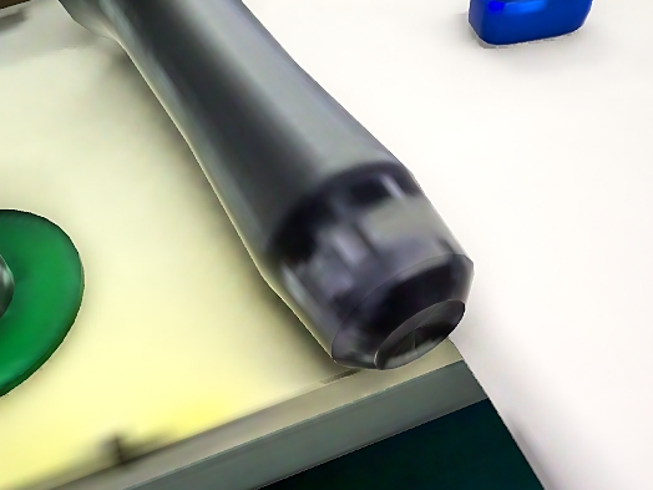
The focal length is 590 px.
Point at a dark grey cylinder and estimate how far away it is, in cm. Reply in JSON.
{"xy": [294, 212], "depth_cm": 13.8}
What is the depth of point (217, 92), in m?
0.165
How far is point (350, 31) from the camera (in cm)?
25.4
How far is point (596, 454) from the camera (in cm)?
13.9
